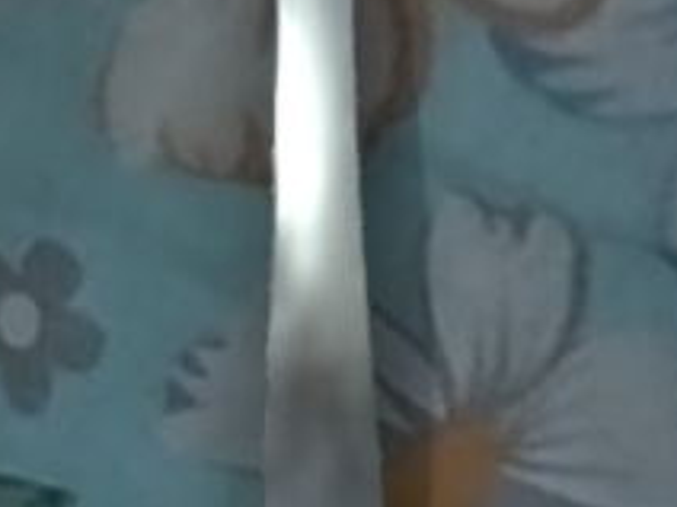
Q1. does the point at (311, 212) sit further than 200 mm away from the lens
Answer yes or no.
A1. no

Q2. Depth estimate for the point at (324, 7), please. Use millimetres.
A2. The point at (324, 7) sits about 101 mm away.

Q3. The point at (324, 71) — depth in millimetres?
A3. I'd estimate 101 mm.

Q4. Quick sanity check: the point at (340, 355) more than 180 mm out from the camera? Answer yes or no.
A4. no

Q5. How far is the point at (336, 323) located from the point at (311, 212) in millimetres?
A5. Approximately 11 mm.

